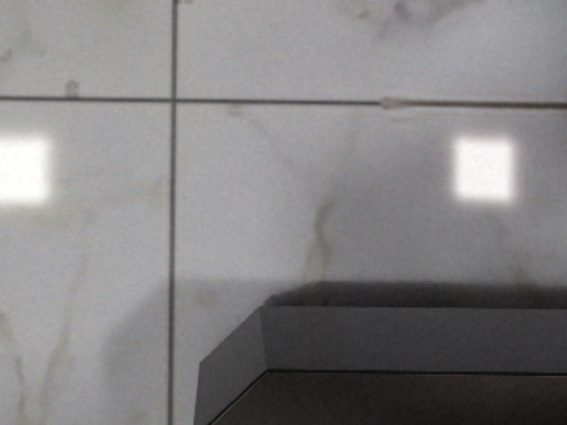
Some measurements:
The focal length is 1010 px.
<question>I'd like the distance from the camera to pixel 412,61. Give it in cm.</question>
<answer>104.6 cm.</answer>
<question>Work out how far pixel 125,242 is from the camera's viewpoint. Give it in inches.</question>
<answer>41.8 in.</answer>
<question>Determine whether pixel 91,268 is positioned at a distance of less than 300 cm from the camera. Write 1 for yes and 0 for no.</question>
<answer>1</answer>
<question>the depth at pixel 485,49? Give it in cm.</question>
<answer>104.9 cm.</answer>
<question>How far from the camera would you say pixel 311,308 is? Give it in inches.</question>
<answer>40.7 in.</answer>
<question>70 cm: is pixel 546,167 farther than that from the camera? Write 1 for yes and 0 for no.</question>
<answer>1</answer>
